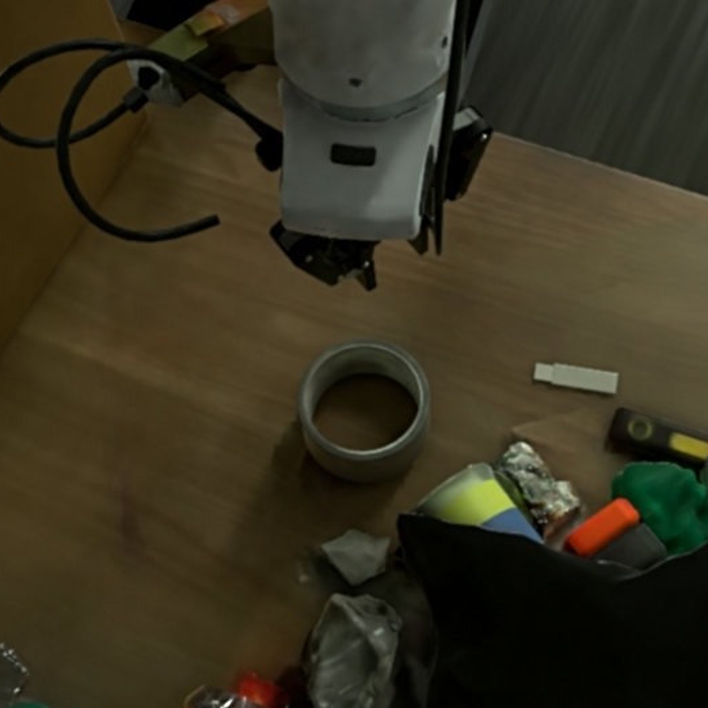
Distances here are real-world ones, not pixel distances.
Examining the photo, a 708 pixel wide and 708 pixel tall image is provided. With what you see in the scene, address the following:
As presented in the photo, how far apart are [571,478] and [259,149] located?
0.37 metres

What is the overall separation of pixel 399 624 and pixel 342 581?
0.165 ft

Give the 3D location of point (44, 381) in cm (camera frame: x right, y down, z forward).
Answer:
(-22.5, 2.0, 93.3)

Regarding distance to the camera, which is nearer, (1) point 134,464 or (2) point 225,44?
(2) point 225,44

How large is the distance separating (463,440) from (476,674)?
0.19 meters

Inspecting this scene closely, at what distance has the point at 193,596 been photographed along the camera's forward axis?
2.831 ft

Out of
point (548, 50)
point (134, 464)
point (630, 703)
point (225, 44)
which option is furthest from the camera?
point (548, 50)

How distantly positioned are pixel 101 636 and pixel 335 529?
0.562 feet

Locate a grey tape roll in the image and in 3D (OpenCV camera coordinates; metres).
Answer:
[351, 361], at (-0.002, 0.005, 0.903)

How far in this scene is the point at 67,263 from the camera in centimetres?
97.2

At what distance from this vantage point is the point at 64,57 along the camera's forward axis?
0.86 metres

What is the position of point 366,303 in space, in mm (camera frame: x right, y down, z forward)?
(9, -37, 945)

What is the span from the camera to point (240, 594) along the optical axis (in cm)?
86.2

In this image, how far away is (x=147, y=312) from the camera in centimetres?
95.2

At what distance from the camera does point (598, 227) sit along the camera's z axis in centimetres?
96.1

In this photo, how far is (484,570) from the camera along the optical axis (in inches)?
30.75

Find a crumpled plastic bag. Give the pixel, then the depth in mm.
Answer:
[356, 642], 799 mm

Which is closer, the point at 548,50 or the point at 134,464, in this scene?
the point at 134,464

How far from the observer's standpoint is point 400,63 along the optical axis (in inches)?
22.00
